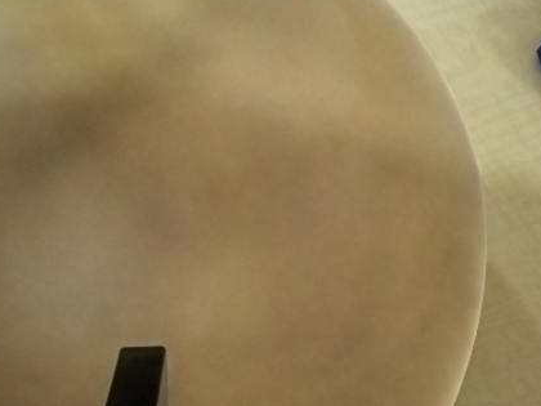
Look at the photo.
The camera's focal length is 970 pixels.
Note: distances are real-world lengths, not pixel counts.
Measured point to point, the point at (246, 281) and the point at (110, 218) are 1.4 inches apart.
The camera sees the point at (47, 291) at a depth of 8.6 inches.
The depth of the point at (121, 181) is 8.9 inches.
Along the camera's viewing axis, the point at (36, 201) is 8.8 inches out.
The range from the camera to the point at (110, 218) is 8.8 inches.
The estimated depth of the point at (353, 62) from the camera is 10.7 inches.
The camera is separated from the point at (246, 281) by 9.2 inches.
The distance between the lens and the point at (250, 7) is 10.6 inches.
